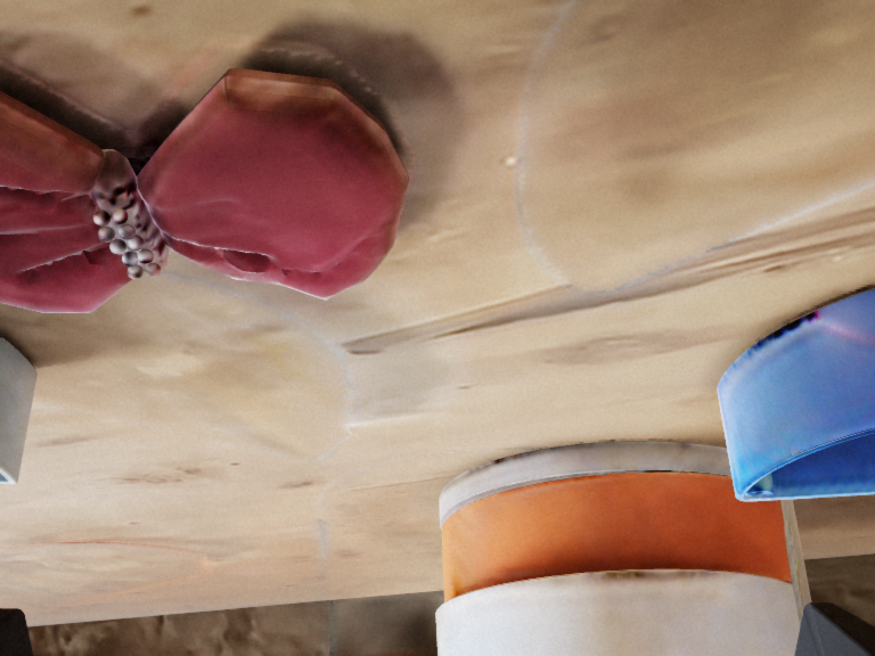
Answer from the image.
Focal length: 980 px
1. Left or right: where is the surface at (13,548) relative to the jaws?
Left.
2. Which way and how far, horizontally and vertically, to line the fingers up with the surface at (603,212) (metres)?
Right by 0.028 m; up by 0.034 m.
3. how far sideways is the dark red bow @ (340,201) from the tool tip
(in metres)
Left by 0.009 m.
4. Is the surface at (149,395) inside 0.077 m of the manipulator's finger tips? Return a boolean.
False
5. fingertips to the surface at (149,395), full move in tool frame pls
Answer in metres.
Left by 0.058 m; down by 0.021 m; forward by 0.101 m.
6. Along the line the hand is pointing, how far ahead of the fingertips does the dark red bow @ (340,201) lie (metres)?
Approx. 0.033 m.
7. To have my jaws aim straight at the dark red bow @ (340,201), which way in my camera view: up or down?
Up.
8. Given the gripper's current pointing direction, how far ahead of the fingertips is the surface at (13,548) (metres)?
Approx. 0.187 m.
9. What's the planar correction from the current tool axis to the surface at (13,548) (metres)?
Left by 0.138 m; down by 0.126 m.
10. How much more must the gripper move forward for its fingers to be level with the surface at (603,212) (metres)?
Approx. 0.056 m.
